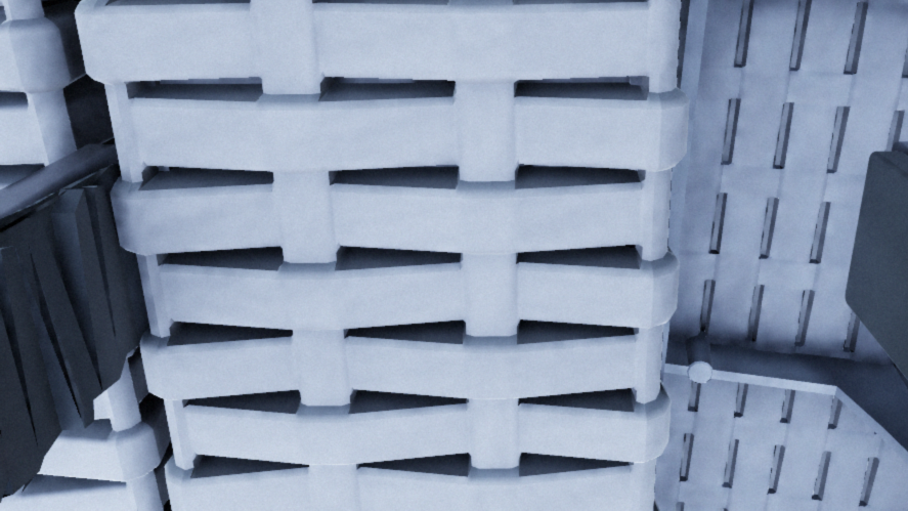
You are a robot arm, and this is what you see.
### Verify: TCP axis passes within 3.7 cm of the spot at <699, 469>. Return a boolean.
false

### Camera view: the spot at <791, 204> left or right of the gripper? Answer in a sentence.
The spot at <791, 204> is positioned to the gripper's right.

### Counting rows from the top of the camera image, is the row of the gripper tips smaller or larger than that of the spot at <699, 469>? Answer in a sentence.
The row number is smaller for the gripper tips.

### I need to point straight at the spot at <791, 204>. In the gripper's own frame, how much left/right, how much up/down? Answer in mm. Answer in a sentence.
The sideways and vertical offset from the gripper's axis to the spot at <791, 204> is 52 mm to the right and 18 mm down.

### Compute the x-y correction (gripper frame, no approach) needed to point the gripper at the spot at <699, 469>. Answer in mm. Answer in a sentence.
The in-plane displacement from the gripper axis to the spot at <699, 469> amounts to 40 mm to the right and 80 mm down.

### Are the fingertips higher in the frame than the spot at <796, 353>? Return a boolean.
True.

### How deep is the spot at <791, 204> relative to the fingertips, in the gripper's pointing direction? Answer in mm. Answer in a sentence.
The approach depth from the fingertips to the spot at <791, 204> is about 49 mm.

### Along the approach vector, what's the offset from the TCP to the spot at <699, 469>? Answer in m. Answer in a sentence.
Moving straight along its axis, the tool tip reaches the level of the spot at <699, 469> after 0.049 m.

